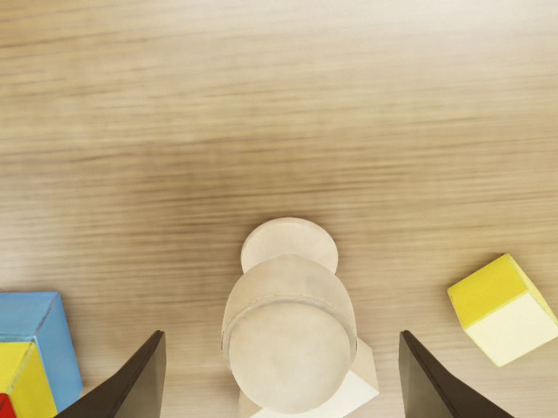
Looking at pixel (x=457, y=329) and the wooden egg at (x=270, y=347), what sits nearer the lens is the wooden egg at (x=270, y=347).
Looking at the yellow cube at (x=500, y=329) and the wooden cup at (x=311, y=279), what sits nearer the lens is the wooden cup.
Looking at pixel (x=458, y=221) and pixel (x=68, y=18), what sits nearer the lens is pixel (x=68, y=18).
